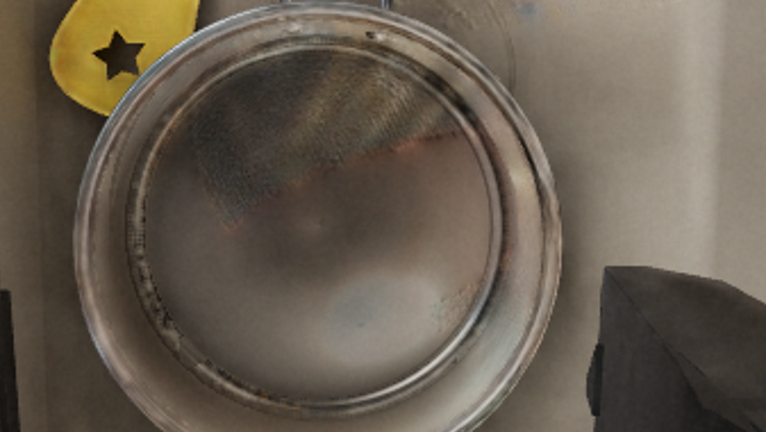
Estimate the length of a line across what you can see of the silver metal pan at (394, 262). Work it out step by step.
Physical size: about 8.2 cm
Edge pixels: (80, 182), (463, 46)
Size in pixels = sqrt((463 - 80)^2 + (182 - 46)^2) = 406 px
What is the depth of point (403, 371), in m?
0.23
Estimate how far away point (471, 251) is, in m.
0.23
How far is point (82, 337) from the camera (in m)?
0.23
